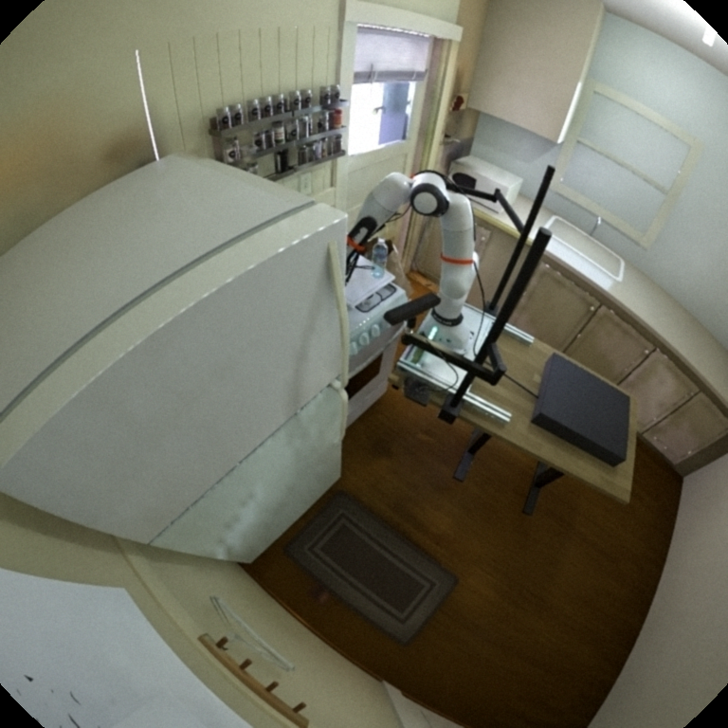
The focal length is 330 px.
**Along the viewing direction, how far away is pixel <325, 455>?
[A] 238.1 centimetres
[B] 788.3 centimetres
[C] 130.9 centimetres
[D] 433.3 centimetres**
C

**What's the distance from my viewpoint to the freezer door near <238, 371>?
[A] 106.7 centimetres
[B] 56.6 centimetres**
B

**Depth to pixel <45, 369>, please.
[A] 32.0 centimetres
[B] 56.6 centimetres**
A

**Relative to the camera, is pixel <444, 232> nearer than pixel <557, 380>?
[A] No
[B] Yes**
B

